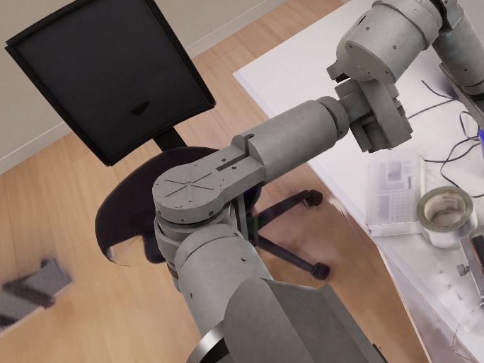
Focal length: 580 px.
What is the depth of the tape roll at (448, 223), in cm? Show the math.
Actual size ≈ 11.5 cm
Edges: (439, 186), (454, 247)
Size in pixels = √((454 - 439)² + (247 - 186)²) = 63 px
Distance from the camera = focal length · actual size / size in pixels = 580 · 11.5 / 63 = 105.9 cm
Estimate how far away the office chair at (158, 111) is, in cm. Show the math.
Actual size ≈ 47.0 cm
Edges: (87, 146), (208, 88)
Size in pixels = √((208 - 87)² + (146 - 88)²) = 134 px
Distance from the camera = focal length · actual size / size in pixels = 580 · 47.0 / 134 = 203.4 cm
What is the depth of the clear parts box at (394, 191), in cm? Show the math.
Actual size ≈ 11.1 cm
Edges: (368, 191), (424, 191)
Size in pixels = 424 - 368 = 56 px
Distance from the camera = focal length · actual size / size in pixels = 580 · 11.1 / 56 = 115.0 cm
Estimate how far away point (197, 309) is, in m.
0.588
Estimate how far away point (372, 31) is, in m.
0.553
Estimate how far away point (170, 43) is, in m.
1.970
